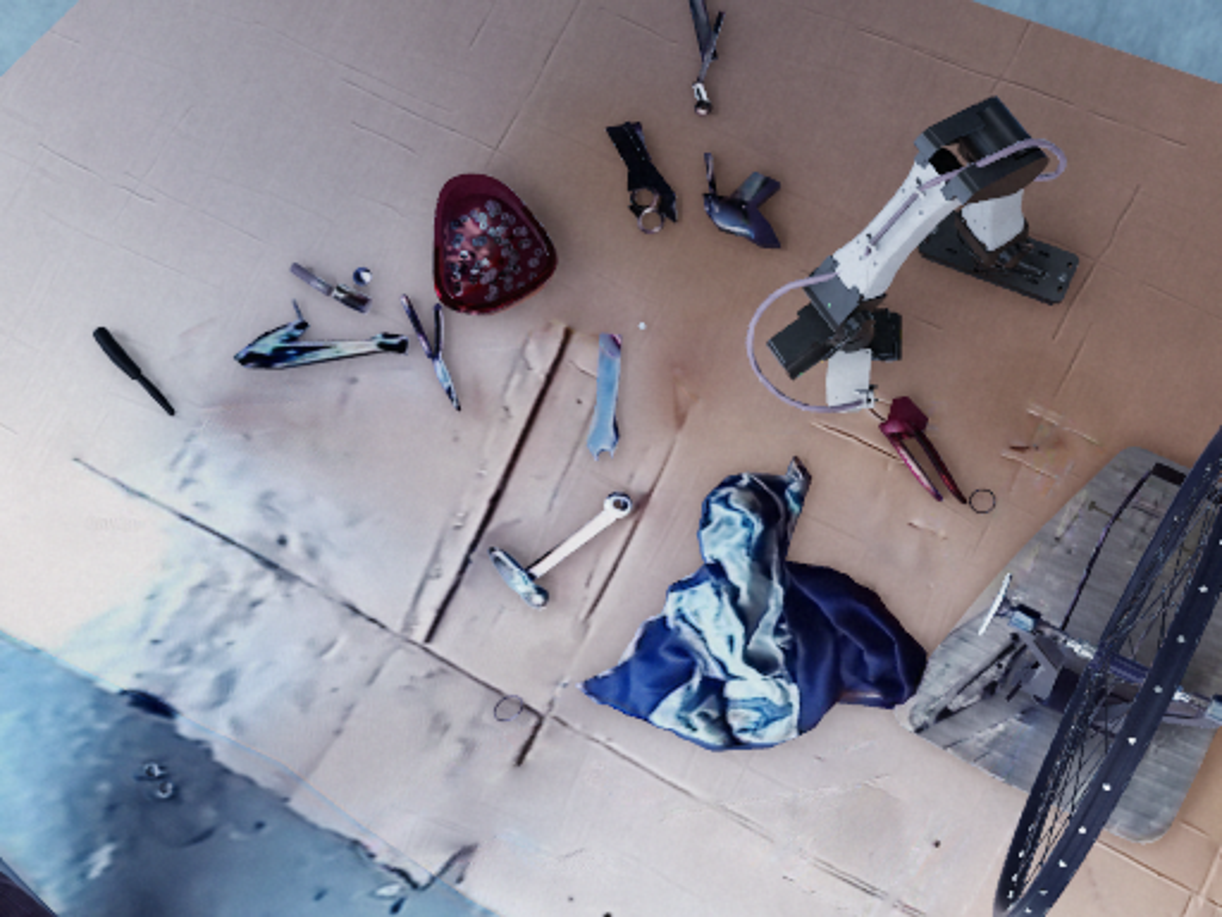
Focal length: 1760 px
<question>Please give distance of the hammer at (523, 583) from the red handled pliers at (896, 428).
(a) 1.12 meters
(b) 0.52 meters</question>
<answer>(b)</answer>
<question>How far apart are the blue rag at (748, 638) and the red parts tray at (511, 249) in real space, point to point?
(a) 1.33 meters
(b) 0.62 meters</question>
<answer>(b)</answer>
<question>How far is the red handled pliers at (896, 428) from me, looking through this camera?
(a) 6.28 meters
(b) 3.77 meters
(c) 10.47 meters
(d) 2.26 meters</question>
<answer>(d)</answer>
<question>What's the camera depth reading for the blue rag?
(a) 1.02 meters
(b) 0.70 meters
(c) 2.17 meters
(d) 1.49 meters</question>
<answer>(c)</answer>
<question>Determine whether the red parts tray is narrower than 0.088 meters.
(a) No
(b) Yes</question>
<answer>(a)</answer>
